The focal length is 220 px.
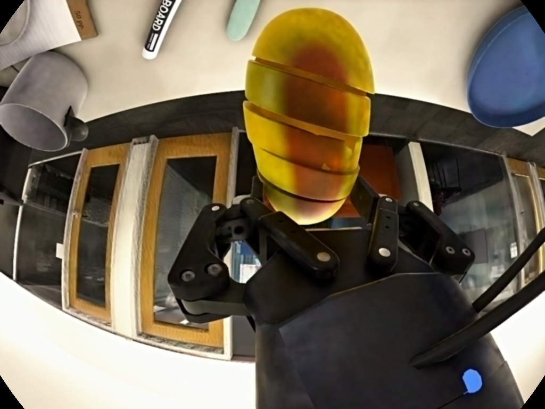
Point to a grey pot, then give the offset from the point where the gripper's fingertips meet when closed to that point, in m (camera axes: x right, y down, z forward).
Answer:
[51,100], offset (-0.267, -0.095, -0.039)

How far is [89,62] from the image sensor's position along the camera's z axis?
0.16 meters

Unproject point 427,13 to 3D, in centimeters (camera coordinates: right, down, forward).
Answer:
(14.6, -18.1, 11.6)

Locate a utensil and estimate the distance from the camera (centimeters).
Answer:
[239,15], 14.4 centimeters

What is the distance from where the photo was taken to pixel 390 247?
0.260ft

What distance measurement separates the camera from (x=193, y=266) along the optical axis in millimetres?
77

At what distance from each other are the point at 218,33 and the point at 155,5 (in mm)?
72

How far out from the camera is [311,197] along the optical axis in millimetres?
139

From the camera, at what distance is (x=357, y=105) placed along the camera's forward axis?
0.339 ft

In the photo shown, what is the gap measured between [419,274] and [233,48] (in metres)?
0.24

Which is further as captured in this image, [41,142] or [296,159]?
[41,142]

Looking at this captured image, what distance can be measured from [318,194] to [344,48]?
0.09 m

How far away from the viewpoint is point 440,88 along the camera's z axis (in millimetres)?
208

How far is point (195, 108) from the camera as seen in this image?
5.763ft

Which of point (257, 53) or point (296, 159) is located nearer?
point (257, 53)

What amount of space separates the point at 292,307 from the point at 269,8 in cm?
22.3

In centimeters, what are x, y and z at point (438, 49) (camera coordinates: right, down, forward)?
(18.3, -17.1, 15.2)

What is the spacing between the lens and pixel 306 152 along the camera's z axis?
0.12 meters

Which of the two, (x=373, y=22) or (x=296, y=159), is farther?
(x=373, y=22)
